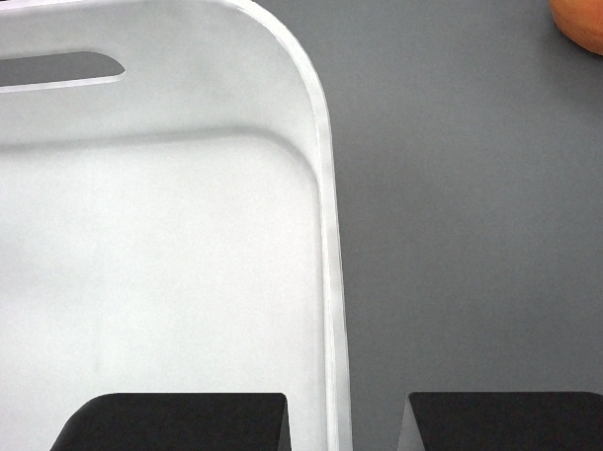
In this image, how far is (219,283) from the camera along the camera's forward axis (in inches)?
8.29

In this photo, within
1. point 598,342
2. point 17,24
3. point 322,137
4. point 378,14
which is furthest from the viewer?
point 378,14

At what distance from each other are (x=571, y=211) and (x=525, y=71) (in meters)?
0.106

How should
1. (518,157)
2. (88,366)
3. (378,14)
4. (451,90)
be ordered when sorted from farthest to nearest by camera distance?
(378,14)
(451,90)
(518,157)
(88,366)

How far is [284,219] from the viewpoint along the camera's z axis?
21.0 cm

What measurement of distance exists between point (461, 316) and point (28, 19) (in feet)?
0.830

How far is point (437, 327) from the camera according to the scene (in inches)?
11.65

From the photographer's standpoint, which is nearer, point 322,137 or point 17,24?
point 322,137

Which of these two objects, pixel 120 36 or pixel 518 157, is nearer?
pixel 120 36

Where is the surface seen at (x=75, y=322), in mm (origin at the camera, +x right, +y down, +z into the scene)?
(-96, 41, 219)

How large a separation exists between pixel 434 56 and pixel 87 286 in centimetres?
27.7

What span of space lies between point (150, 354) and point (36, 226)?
7.8cm

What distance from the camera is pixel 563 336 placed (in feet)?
0.943

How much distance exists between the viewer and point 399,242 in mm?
317

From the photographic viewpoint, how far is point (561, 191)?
1.046 feet

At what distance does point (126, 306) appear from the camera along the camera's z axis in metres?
0.216

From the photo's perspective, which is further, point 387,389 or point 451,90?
point 451,90

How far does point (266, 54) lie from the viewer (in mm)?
141

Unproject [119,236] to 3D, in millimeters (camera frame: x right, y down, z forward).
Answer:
(-78, 5, 221)

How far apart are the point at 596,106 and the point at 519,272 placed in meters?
0.130

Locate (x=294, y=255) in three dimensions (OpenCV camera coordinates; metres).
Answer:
(-0.003, 0.012, 0.207)

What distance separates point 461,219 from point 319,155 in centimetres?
22.3

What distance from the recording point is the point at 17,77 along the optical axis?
395 millimetres
